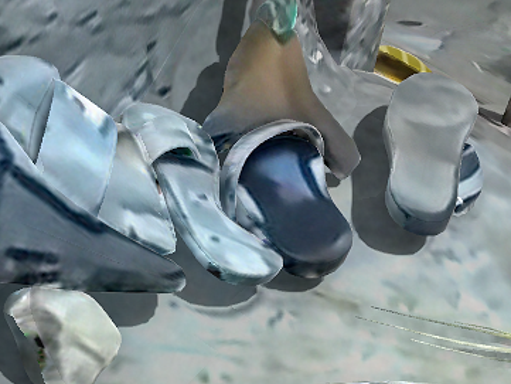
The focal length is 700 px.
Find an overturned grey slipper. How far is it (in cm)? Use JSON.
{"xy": [418, 108], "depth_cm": 73.3}
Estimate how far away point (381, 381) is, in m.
0.542
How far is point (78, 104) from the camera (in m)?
0.486
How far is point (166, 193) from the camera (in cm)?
57.0
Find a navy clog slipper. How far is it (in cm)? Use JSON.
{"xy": [293, 186], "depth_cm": 61.6}
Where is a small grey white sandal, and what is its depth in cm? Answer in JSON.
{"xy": [198, 189], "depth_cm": 59.0}
